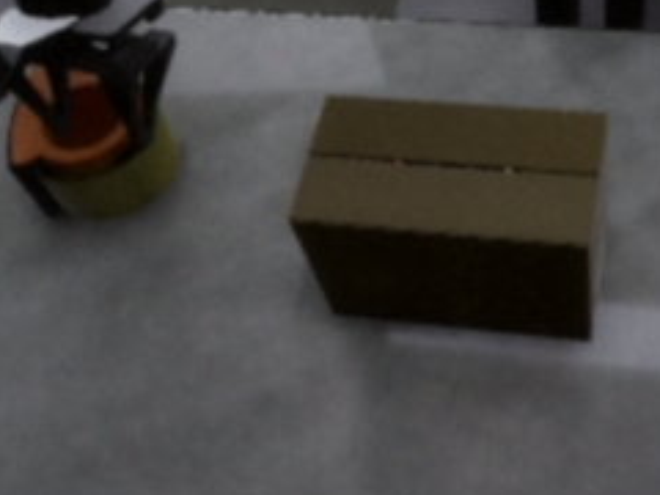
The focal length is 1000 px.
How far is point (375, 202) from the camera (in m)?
0.58
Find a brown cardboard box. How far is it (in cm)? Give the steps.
Position in the image: (507, 270)
Opposite edges: (294, 195), (605, 228)
Size in the image = √((605 − 294)² + (228 − 195)²) = 313 px
Physical size ≈ 18.4 cm
Distance from the camera = focal length × physical size / size in the image = 1000 × 18.4 / 313 = 58.8 cm
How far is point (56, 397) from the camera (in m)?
0.68
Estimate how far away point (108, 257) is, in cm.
73.0
